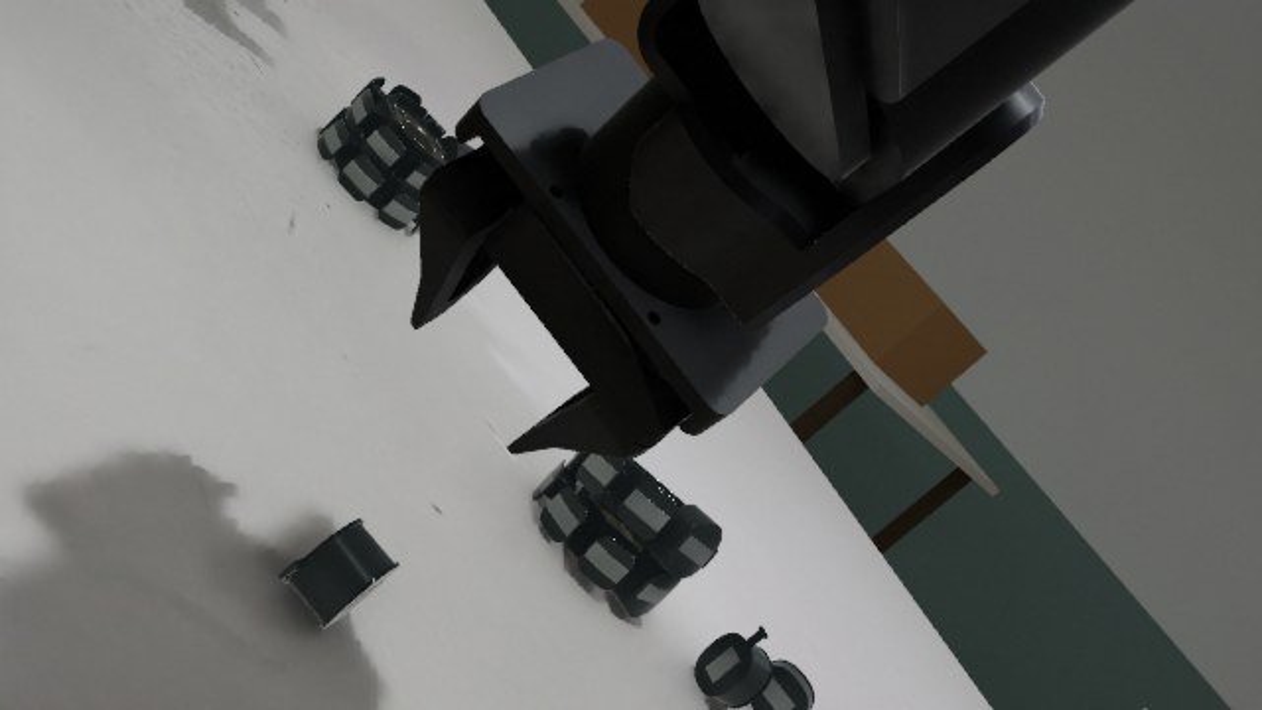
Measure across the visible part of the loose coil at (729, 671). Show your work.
Actual size ~ 3.8 cm
Edge pixels: (696, 679), (770, 662)
Size in the image = sqrt((770 - 696)**2 + (679 - 662)**2) = 76 px
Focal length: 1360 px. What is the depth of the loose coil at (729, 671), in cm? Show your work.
Distance = focal length * actual size / size in the image = 1360 * 3.8 / 76 = 68.0 cm
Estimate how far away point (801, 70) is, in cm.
21.8
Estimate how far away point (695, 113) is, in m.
0.305
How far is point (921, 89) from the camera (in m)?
0.228
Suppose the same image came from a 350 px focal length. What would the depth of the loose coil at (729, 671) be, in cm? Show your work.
Distance = focal length * actual size / size in the image = 350 * 3.8 / 76 = 17.5 cm
